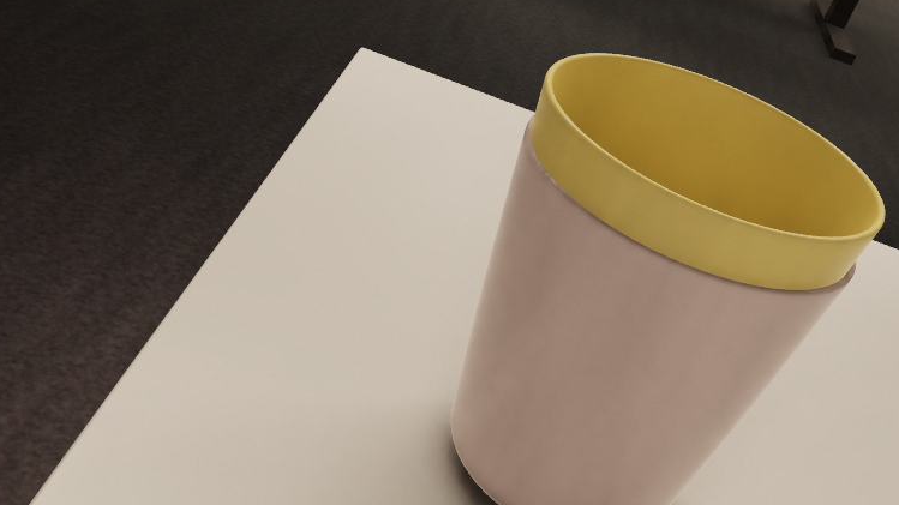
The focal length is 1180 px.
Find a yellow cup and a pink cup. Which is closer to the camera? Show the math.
Yellow cup: pixel (677, 146), depth ≈ 28.4 cm
Pink cup: pixel (570, 424), depth ≈ 24.6 cm
Comparison: 24.6 < 28.4
Closer: pink cup
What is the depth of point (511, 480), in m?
0.262
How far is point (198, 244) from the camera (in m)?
1.688
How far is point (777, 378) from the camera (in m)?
0.363
